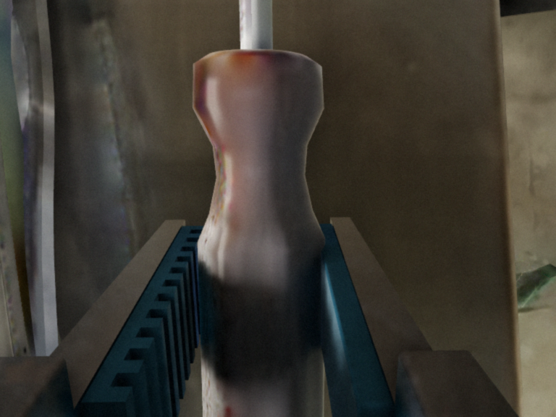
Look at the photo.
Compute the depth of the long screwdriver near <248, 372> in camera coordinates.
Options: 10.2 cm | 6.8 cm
6.8 cm
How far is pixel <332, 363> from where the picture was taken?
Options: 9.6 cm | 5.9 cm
5.9 cm
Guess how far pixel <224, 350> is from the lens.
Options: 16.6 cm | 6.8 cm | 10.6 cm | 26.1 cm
6.8 cm
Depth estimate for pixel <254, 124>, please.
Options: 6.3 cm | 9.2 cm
6.3 cm
